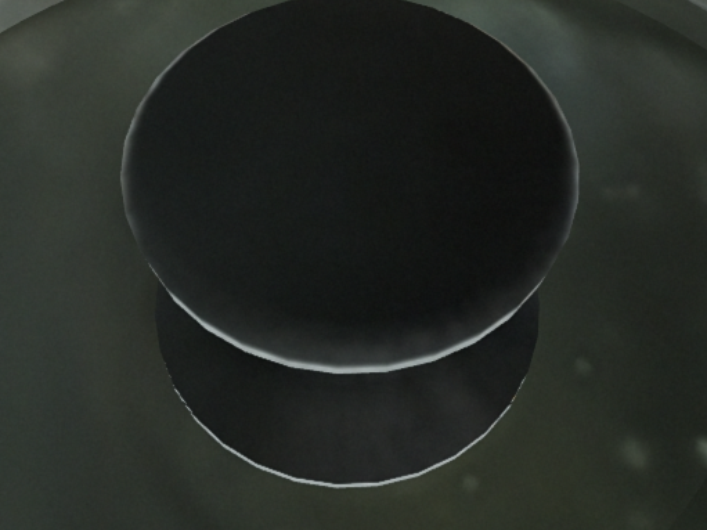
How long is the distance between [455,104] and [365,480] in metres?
0.042

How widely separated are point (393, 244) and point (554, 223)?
0.60 inches

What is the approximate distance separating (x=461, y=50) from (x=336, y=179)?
0.83 inches

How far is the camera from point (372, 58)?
9.0 cm

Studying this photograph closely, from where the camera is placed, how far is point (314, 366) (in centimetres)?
7.9

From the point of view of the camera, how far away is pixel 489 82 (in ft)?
0.293

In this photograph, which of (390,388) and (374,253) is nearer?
(374,253)

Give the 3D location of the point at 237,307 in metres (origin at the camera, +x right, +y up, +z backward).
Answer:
(-0.010, -0.004, -0.077)

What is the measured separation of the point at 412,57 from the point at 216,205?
2.6 centimetres

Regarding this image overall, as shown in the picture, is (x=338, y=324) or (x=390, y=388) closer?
(x=338, y=324)

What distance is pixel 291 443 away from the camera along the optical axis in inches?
3.95

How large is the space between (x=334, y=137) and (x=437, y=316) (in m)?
0.020

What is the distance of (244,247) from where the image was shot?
7.9cm

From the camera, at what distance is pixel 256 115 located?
8.6 centimetres

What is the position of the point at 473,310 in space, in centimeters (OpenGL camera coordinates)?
(1.0, -0.4, -7.8)

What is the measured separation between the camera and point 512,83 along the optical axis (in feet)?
0.294

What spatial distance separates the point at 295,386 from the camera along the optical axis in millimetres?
101

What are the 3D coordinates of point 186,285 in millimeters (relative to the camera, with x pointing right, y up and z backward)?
(-15, -2, -79)

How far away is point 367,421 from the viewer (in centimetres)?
10.0

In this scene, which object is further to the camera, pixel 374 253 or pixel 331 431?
pixel 331 431

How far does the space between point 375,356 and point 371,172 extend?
17 mm
